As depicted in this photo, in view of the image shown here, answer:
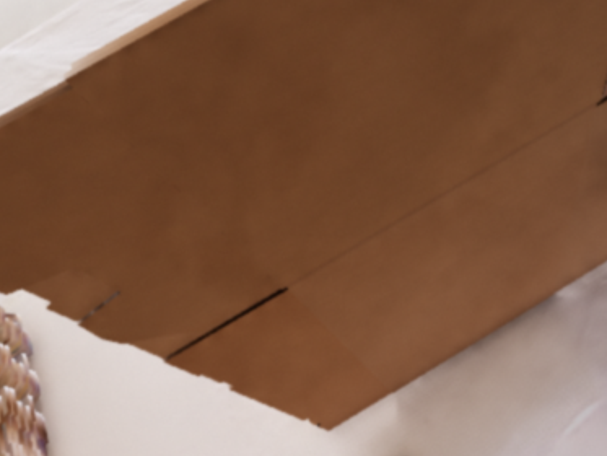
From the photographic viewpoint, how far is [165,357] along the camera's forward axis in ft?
0.593

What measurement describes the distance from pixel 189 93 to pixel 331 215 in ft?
0.203

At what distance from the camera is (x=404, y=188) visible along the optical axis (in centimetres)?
15.9

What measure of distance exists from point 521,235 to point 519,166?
0.189 feet

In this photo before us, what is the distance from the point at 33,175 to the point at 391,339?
0.188 m

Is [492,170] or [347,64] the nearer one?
[347,64]

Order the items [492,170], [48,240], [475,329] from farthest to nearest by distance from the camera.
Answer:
[475,329] > [492,170] > [48,240]

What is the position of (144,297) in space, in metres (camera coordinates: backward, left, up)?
(-0.150, 0.045, -0.021)

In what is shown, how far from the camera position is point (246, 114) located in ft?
0.381

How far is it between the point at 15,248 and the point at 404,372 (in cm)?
23.8

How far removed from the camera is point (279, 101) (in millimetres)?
117

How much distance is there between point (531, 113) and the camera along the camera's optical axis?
6.12 inches

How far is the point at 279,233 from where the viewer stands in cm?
15.2

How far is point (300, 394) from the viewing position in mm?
256

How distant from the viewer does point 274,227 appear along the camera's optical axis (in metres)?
0.149

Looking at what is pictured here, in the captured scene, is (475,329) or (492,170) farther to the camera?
(475,329)

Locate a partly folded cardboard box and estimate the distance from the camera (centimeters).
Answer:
(370, 212), 16.2 centimeters

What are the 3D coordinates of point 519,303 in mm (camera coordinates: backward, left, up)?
(-298, -143, -50)
